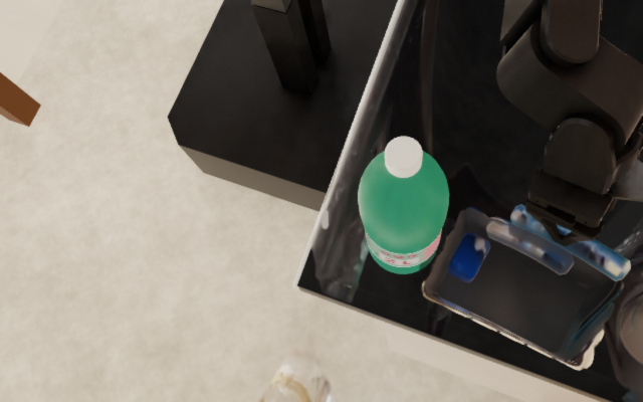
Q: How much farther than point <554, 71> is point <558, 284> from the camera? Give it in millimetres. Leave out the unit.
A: 263
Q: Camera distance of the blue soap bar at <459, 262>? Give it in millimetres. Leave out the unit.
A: 690
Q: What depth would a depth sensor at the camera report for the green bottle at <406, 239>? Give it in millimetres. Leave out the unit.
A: 561
